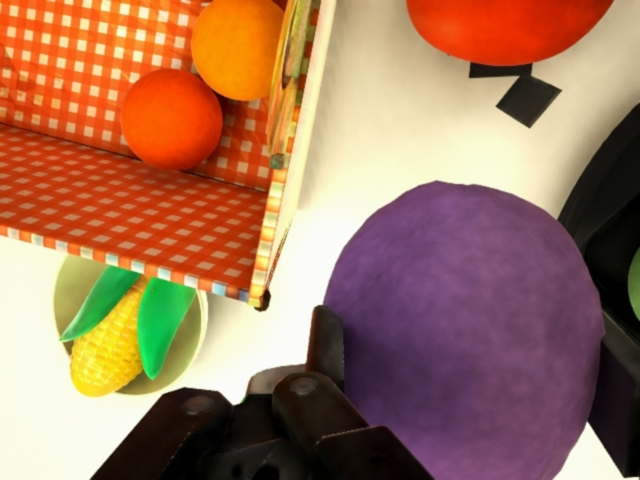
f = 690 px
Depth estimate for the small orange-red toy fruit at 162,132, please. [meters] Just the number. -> 0.295
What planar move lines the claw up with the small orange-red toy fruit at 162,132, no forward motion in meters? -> 0.103 to the left, then 0.031 up
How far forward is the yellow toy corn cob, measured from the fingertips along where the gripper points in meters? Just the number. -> 0.127
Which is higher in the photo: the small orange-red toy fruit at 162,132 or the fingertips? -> the small orange-red toy fruit at 162,132
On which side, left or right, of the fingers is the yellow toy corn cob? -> left
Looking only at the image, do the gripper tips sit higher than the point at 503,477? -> yes
